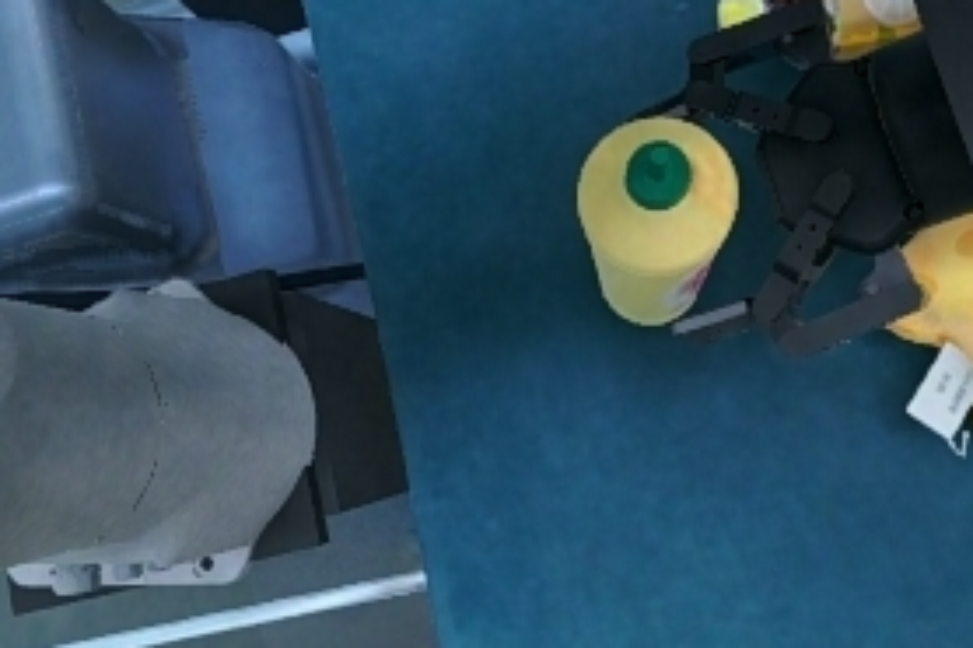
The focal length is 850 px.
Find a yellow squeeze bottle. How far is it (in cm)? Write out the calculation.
Pixel: (656, 257)
Edges: (581, 182), (716, 250)
Size in pixels = sqrt((716 - 581)^2 + (250 - 182)^2) = 151 px
Real size ≈ 5.5 cm
Distance = focal length * real size / size in pixels = 850 * 5.5 / 151 = 31.0 cm
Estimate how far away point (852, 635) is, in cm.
45.7
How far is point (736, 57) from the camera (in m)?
0.389
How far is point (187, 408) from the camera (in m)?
0.399
